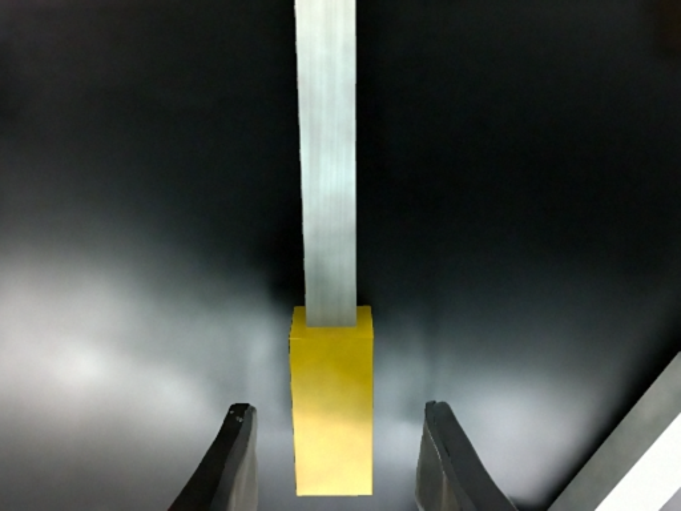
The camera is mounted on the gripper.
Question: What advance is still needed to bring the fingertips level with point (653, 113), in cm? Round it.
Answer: 2 cm

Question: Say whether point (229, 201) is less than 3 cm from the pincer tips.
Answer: no

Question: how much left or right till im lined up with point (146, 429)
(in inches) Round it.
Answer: left by 2 in

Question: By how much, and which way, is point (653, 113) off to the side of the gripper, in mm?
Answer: right by 64 mm

